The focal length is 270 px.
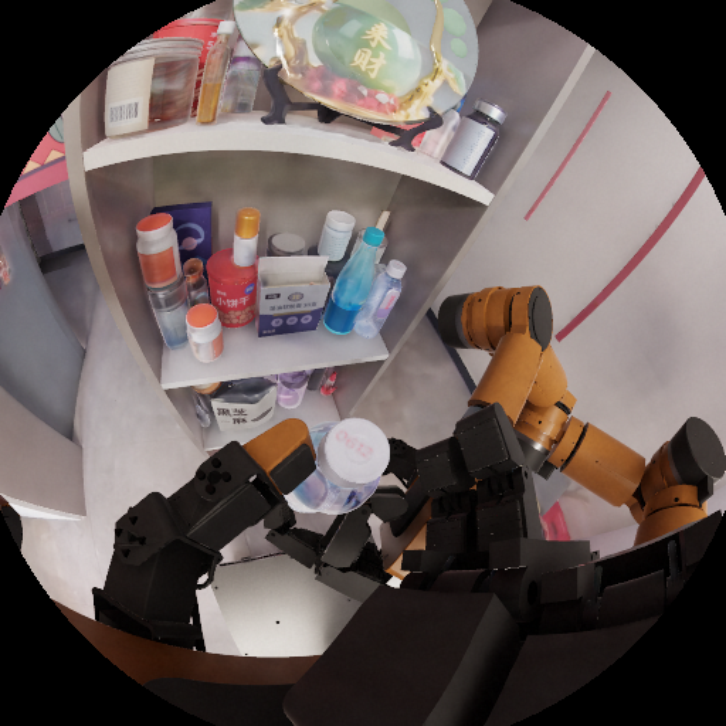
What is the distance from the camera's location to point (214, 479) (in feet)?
0.291

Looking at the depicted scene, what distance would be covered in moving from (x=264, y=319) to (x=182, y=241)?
8.00 inches

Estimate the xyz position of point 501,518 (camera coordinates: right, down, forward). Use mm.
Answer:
(58, 65, 89)

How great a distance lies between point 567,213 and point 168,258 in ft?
5.371

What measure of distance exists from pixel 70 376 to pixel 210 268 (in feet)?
4.569

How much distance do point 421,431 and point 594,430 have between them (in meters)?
1.197

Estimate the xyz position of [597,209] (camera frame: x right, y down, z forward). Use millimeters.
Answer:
(1158, -760, 812)

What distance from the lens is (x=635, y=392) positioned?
79.8 cm

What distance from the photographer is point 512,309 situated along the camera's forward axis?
25.2 cm

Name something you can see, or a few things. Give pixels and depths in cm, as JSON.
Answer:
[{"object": "small orange-capped bottle", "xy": [248, 255], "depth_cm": 38.2}, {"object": "translucent bottle", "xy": [244, 95], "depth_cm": 19.2}, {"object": "dark pill bottle", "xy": [457, 159], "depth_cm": 25.4}, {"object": "jar", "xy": [177, 121], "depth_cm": 12.3}, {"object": "clear bottle", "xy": [380, 297], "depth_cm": 46.5}]

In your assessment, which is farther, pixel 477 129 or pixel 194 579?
pixel 477 129

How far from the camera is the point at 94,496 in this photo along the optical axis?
2.252 ft

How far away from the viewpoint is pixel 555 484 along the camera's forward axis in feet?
3.557

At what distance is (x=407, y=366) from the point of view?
1.744 m

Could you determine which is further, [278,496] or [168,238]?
[168,238]

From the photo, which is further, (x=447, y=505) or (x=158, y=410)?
(x=158, y=410)

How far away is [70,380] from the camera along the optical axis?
81.2 centimetres

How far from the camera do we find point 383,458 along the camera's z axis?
0.120m
